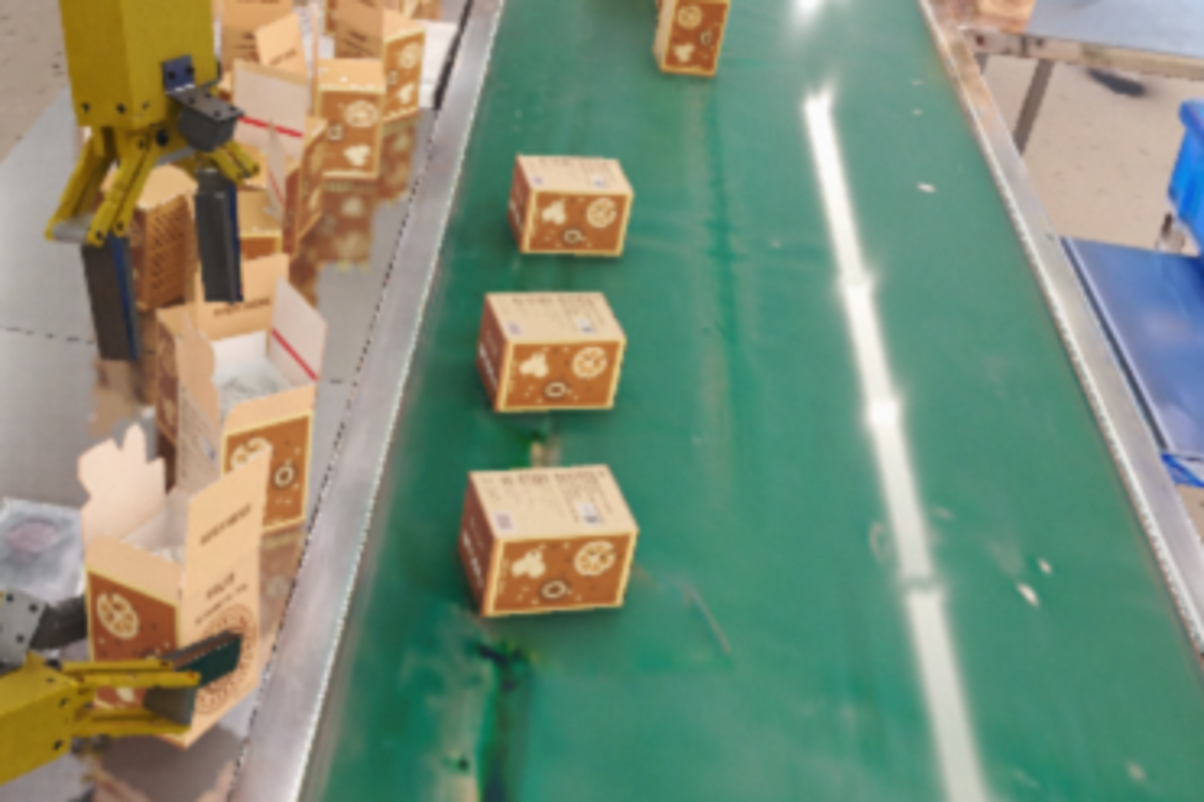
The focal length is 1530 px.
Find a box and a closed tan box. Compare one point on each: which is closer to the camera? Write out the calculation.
Box: at (206, 537), depth ≈ 84.0 cm
Closed tan box: at (576, 563), depth ≈ 104.8 cm
Compare the depths: 84.0 < 104.8
Closer: box
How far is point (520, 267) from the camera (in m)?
1.479
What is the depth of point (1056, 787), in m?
0.987
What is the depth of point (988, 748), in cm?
100.9
